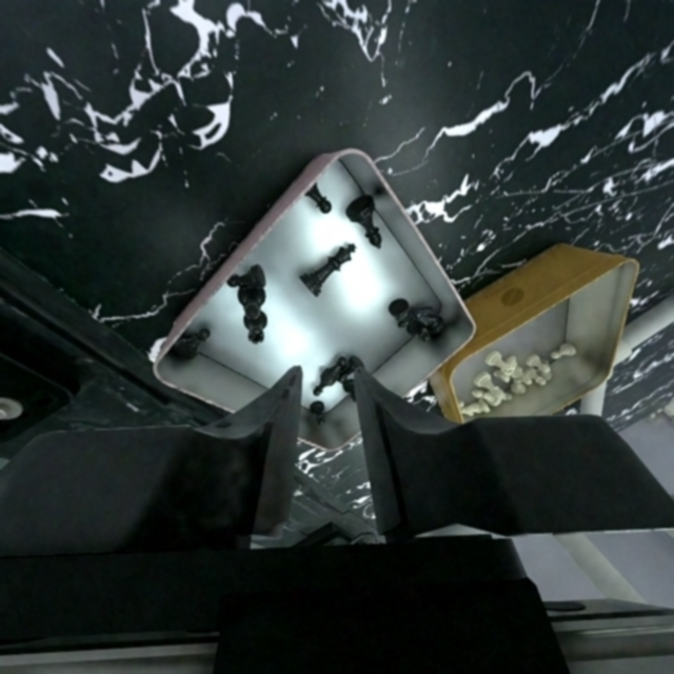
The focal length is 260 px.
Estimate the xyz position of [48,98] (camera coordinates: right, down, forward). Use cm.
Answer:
(-13.4, -11.1, 11.9)

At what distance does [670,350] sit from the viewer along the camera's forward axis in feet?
1.471

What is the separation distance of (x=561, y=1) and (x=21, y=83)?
292 millimetres

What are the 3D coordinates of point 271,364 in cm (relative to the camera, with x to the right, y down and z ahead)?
(-5.8, 2.4, 22.4)

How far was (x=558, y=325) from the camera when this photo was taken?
0.312 meters

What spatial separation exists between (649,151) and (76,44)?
407 millimetres

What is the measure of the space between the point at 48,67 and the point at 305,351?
0.201 metres

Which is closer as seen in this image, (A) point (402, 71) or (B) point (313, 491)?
(A) point (402, 71)

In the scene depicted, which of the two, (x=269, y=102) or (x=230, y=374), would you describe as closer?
(x=269, y=102)

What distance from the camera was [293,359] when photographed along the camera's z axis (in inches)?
8.95

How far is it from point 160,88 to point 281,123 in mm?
59

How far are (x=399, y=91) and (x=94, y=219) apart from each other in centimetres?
19.4

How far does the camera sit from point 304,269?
0.188 m

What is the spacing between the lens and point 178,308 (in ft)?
0.601

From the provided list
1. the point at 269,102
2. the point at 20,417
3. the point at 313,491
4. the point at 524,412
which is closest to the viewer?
the point at 269,102

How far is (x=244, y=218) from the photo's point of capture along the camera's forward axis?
0.544 feet

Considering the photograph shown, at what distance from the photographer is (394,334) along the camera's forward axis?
0.805 feet

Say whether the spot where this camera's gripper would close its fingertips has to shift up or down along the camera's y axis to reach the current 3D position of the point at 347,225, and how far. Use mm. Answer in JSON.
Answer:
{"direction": "up", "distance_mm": 94}

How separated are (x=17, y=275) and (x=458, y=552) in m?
0.249

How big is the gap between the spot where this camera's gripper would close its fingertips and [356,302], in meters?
0.089

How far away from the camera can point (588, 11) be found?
159 millimetres

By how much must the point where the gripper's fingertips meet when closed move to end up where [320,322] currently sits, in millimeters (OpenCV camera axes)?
(-8, -27, 75)

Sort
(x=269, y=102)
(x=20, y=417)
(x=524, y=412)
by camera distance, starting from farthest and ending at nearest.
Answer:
(x=524, y=412) → (x=20, y=417) → (x=269, y=102)

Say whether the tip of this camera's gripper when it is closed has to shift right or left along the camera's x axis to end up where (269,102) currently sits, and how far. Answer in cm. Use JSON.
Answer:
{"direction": "left", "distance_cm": 3.2}

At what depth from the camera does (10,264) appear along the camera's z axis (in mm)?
151

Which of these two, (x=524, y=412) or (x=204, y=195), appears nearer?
(x=204, y=195)

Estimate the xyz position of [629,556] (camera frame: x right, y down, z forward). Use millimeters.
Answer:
(569, 428, 498)
